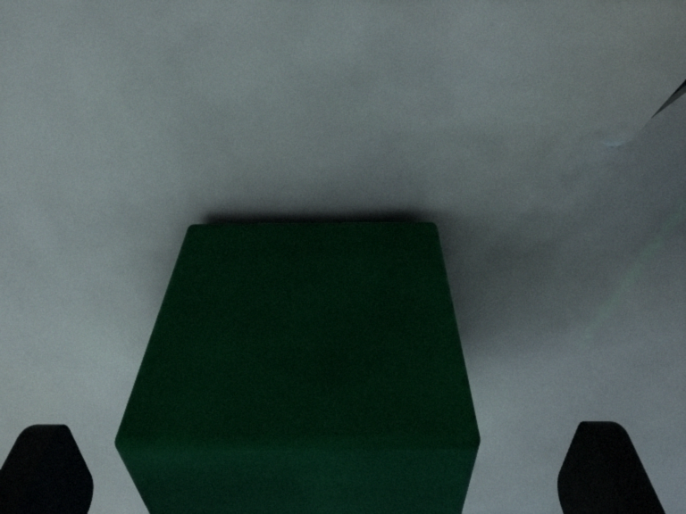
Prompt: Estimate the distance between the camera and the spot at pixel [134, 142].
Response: 10.7 cm

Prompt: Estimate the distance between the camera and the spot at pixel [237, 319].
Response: 9.3 cm

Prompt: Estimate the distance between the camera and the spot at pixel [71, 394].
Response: 15.2 cm

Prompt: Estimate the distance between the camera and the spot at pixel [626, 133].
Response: 10.2 cm

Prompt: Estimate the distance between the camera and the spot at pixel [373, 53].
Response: 9.6 cm

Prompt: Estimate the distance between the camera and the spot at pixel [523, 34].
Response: 9.2 cm

